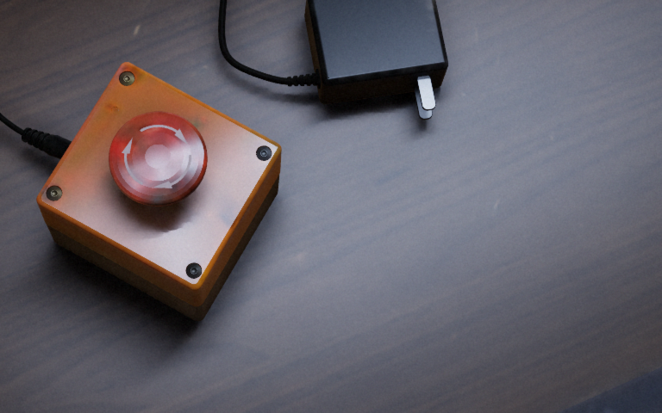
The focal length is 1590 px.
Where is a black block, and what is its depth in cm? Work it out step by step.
Position in the image: (403, 54)
Edges: (308, 41), (448, 62)
Size in pixels = √((448 - 308)² + (62 - 41)²) = 142 px
True size ≈ 6.3 cm
Depth = focal length · true size / size in pixels = 1590 · 6.3 / 142 = 70.5 cm
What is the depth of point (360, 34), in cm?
70.3
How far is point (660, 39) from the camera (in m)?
0.743
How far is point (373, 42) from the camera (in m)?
0.703
